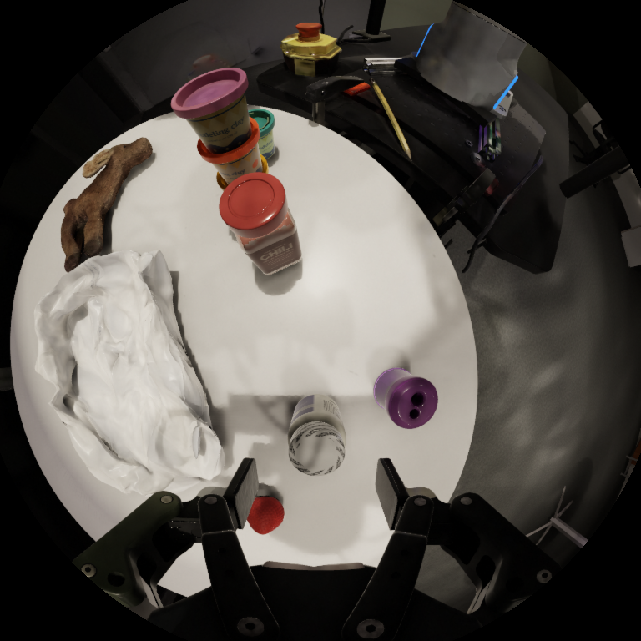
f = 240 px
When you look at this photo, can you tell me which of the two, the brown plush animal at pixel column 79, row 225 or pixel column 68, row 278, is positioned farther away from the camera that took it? the brown plush animal at pixel column 79, row 225
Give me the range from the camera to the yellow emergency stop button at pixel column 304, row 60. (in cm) 20.5 centimetres
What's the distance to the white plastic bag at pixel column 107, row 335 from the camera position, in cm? 22.6 centimetres
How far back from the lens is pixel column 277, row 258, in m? 0.197 metres
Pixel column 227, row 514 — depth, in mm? 61 millimetres
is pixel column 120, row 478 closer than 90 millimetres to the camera no
